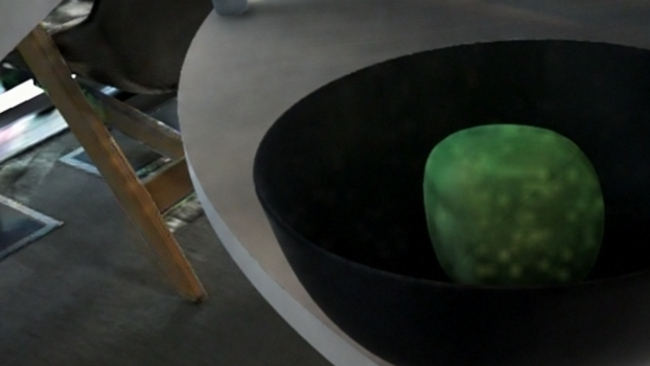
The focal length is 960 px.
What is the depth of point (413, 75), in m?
0.386
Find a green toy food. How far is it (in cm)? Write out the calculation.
Location: (484, 214)
Edges: (425, 204), (604, 204)
Span in pixels = 604 - 425 = 179 px
Actual span ≈ 5.7 cm
Distance from the camera = focal length × actual span / span in pixels = 960 × 5.7 / 179 = 30.6 cm
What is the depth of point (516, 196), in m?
0.297
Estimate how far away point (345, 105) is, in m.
0.372
